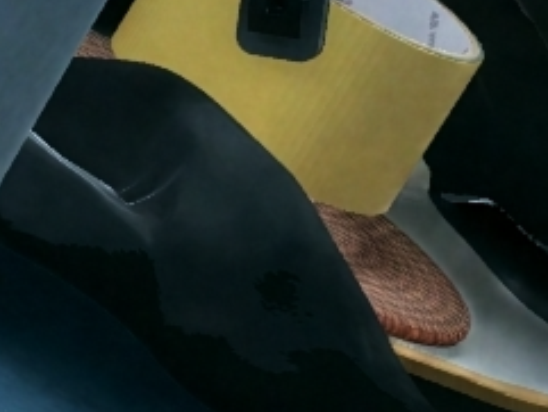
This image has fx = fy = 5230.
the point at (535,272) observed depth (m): 1.60
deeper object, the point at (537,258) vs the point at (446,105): point at (537,258)
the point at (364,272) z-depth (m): 1.38
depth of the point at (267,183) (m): 1.21
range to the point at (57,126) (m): 1.24
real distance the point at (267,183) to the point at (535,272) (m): 0.40
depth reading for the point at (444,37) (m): 1.41
